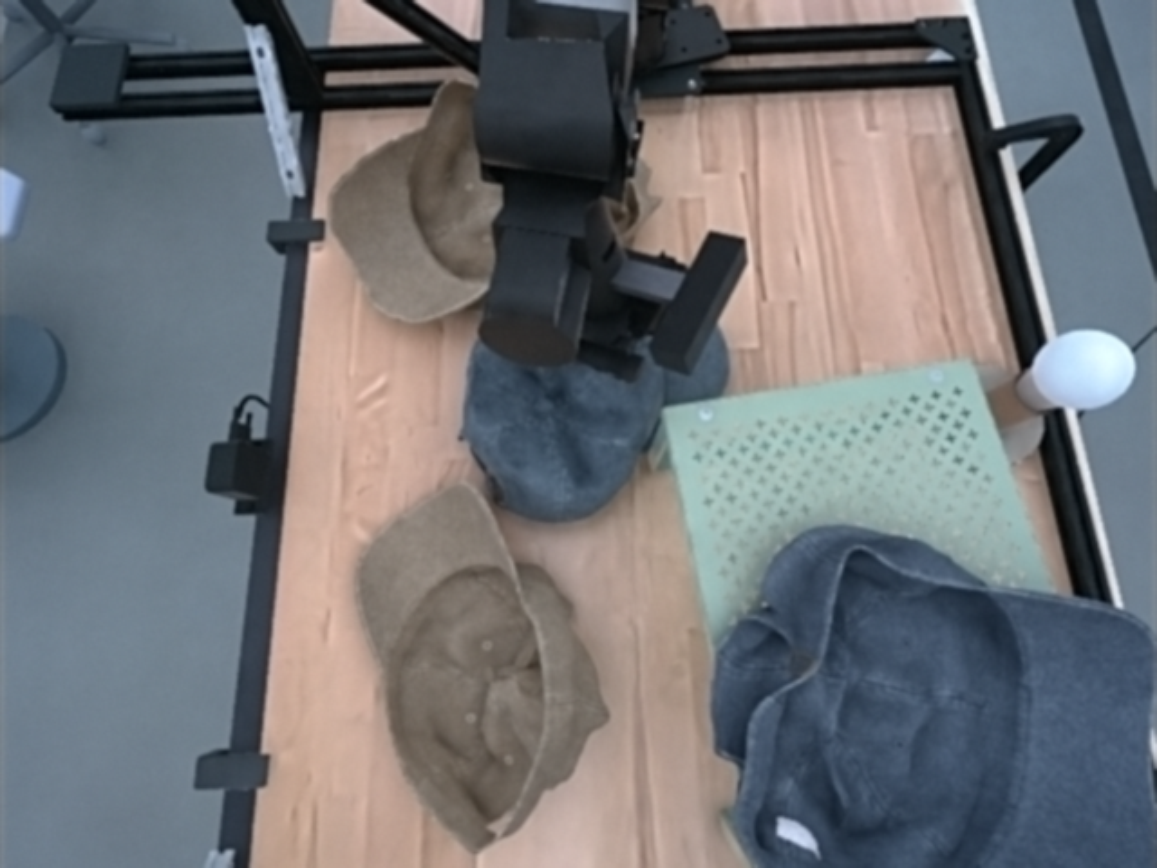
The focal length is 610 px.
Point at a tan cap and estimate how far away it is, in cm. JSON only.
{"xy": [447, 642], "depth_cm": 52.7}
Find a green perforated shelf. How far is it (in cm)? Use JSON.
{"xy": [702, 537], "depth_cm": 41.2}
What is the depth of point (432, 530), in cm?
55.7
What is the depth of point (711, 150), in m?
0.673
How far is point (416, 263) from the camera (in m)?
0.597
